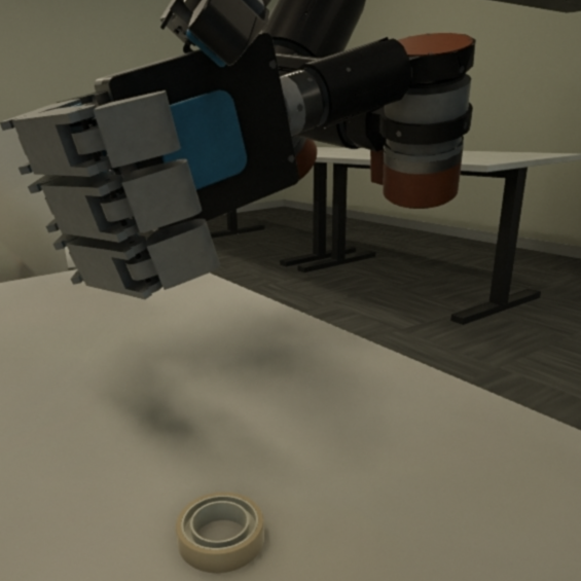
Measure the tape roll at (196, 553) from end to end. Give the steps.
Actual size: about 4.0 cm
Endpoints: (175, 532), (264, 532)
Size in the image = 264 - 175 = 89 px
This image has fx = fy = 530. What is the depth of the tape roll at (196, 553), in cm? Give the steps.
Distance = focal length * actual size / size in the image = 530 * 4.0 / 89 = 23.8 cm
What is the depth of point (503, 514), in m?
0.259
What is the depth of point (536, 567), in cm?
22.9
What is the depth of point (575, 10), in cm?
55.0
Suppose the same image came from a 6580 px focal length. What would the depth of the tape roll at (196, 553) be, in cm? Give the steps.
Distance = focal length * actual size / size in the image = 6580 * 4.0 / 89 = 295.7 cm
